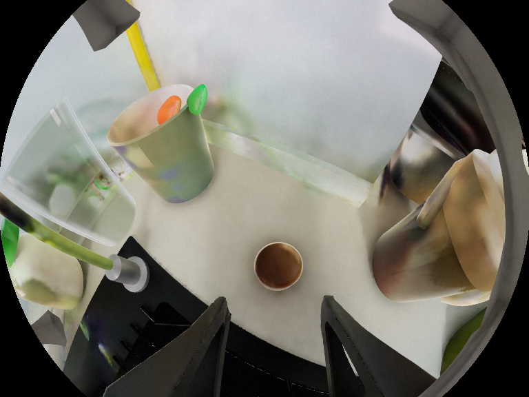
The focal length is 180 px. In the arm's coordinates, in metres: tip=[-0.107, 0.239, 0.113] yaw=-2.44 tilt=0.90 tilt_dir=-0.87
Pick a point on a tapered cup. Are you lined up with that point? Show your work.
Tapered cup: pixel (167, 141)
Where the gripper would land, going straight down: (273, 302)
Gap right in the image: about -0.069 m
Gap up in the image: about 0.091 m
Image right, in the arm's axes = (cos(yaw), sin(yaw)) = (cos(-2.44), sin(-2.44)) = (-0.764, -0.645)
Image up, in the arm's axes = (-sin(yaw), cos(yaw)) = (0.645, -0.764)
Move = gap right * image right + gap up * image up = -0.069 * (-0.764, -0.645) + 0.091 * (0.645, -0.764) = (0.111, -0.025) m
Target = tip + move = (-0.107, 0.239) + (0.111, -0.025) = (0.004, 0.214) m
Length of the move = sqrt(0.111^2 + (-0.025)^2) = 0.114 m
Lined up (within 0.02 m)? 0.114 >= 0.02, so no
